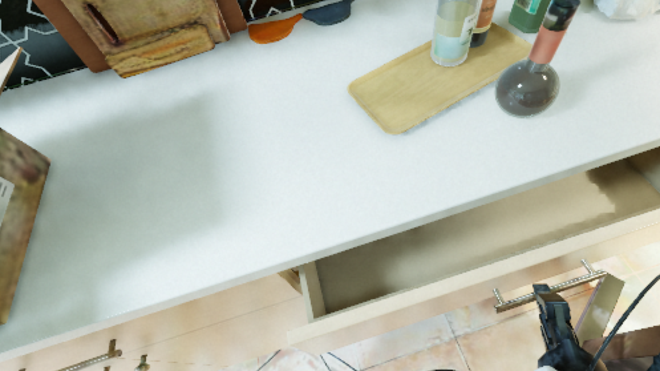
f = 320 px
### How far is the wooden tray at <396, 92> from where the picture was taken?
A: 57.7 centimetres
B: 115.6 centimetres
A

### I'd like to know which is nearer the camera: the surface at <134, 322> or the small cutting board at <183, 41>.
A: the small cutting board at <183, 41>
B: the surface at <134, 322>
B

### Where along the depth axis is the surface at <340, 96>, counting from the camera?
A: 122.4 centimetres
B: 29.7 centimetres
C: 60.3 centimetres
C

